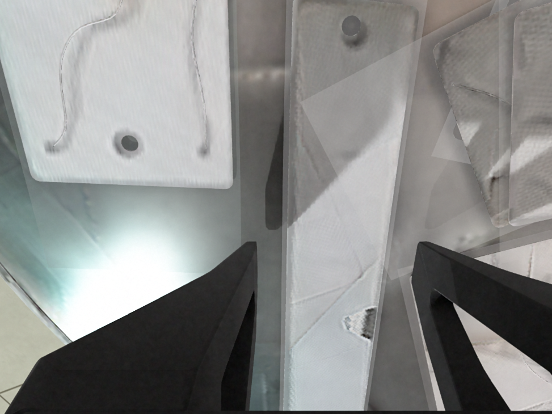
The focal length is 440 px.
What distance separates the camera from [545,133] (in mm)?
109

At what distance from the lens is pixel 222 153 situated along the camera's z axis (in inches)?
4.67

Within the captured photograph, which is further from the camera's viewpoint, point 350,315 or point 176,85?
point 350,315

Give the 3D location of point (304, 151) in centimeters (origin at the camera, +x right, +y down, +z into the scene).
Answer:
(0.8, -1.5, 11.8)

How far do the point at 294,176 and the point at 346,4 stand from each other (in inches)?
1.76

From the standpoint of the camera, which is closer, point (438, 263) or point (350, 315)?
point (438, 263)

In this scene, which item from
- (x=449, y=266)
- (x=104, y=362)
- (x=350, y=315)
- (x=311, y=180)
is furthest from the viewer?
(x=350, y=315)

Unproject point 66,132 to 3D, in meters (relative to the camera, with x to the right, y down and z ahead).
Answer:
(-0.056, -0.020, 0.116)

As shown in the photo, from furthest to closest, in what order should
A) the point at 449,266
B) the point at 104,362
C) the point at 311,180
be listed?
1. the point at 311,180
2. the point at 449,266
3. the point at 104,362

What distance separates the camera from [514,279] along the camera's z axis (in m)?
0.08

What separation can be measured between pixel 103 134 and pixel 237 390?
0.07m

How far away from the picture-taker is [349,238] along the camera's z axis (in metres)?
0.13

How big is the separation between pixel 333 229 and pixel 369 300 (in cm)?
3.0

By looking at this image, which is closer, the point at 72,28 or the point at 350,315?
the point at 72,28

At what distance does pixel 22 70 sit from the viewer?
108 mm

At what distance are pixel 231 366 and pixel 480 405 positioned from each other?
56 mm

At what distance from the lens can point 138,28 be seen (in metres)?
0.10

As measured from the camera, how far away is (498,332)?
79mm

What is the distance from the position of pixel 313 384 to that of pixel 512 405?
7.7cm

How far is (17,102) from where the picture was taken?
112 mm

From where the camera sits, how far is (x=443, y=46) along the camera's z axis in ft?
0.34

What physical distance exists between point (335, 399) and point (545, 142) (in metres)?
0.11

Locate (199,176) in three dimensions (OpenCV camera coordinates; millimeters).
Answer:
(-21, -8, 122)
